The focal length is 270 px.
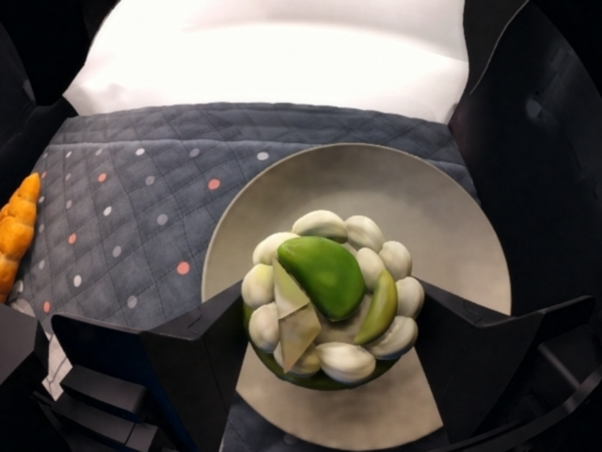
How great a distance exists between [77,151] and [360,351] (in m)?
0.353

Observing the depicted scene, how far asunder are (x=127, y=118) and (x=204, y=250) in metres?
0.214

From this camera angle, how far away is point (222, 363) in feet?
0.228

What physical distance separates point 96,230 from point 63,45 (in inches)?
9.57

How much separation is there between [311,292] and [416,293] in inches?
1.29

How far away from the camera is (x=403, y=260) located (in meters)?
0.081

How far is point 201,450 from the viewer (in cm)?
5.0

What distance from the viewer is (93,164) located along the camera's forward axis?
0.724 ft

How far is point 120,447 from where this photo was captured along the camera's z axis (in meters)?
0.030

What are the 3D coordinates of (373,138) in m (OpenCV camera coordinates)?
(0.066, -0.079, 0.227)

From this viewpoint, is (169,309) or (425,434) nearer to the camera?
(425,434)

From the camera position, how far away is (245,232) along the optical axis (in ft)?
0.552

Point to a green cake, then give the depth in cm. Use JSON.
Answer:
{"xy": [317, 296], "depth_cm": 7.2}

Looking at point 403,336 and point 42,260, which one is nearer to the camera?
point 403,336

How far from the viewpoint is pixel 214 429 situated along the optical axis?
0.060 meters

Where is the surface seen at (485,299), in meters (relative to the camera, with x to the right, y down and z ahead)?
(0.125, 0.050, 0.145)

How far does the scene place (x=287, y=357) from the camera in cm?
6.3

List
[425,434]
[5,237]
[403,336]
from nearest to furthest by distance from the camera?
[403,336] < [425,434] < [5,237]
